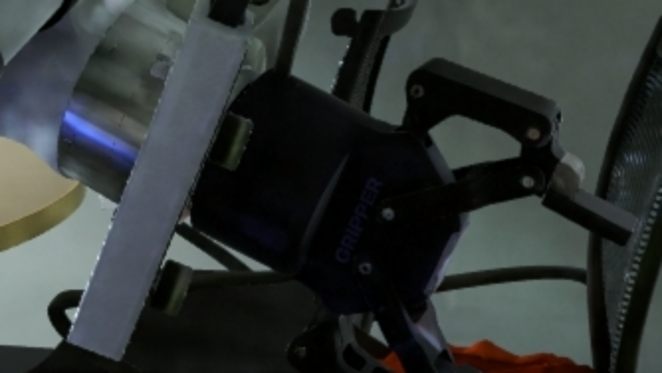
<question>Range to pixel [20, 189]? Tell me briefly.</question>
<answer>Depth: 190.5 centimeters.</answer>
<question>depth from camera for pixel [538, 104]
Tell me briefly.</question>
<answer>Somewhere near 59.7 centimeters.</answer>
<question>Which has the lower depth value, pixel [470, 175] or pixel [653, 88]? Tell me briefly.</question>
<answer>Should be pixel [470, 175].</answer>
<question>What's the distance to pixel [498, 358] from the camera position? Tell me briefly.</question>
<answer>Roughly 181.5 centimeters.</answer>
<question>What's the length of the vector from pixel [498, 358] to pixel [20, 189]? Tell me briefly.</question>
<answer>About 60.9 centimeters.</answer>
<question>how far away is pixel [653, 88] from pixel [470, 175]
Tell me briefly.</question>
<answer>Approximately 112.6 centimeters.</answer>
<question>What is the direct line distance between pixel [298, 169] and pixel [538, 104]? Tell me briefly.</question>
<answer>roughly 9.6 centimeters</answer>
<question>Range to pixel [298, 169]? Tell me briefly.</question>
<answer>Depth: 60.1 centimeters.</answer>
